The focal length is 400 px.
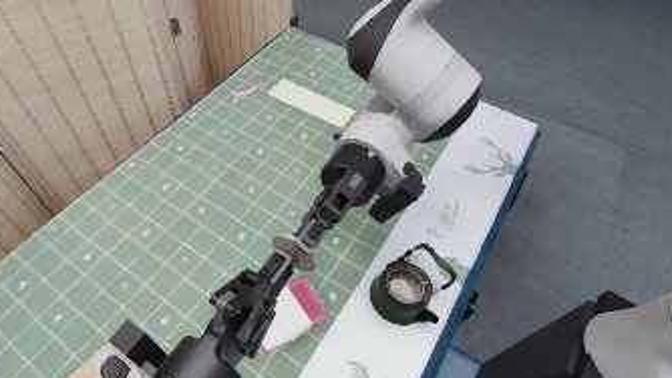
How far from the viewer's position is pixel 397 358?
62.9 centimetres

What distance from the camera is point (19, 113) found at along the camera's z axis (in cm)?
70.2

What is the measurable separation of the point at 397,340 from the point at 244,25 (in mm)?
1185

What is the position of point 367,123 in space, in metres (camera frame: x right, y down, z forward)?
(0.037, -0.087, 0.538)

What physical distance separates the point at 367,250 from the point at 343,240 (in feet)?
0.154

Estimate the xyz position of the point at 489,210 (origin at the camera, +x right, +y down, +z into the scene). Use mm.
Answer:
(289, 41, 824)

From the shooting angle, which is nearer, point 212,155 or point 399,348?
point 399,348

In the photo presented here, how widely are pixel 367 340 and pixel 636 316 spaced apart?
14.28 inches

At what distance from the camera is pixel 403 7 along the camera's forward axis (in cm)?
45.8

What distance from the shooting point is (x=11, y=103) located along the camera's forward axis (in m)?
0.681

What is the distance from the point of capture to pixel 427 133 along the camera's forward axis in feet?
1.758

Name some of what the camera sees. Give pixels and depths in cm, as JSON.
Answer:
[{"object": "cream bookmark", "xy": [320, 103], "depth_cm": 95.9}, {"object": "round kettle lid", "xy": [300, 264], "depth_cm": 45.7}, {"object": "dark green kettle", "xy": [405, 272], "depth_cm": 65.6}]

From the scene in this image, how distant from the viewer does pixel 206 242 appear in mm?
705

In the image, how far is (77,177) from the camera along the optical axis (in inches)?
34.91

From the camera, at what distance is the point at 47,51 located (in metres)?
0.661

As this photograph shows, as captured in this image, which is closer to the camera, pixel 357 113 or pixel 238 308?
pixel 238 308

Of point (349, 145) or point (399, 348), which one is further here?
point (399, 348)
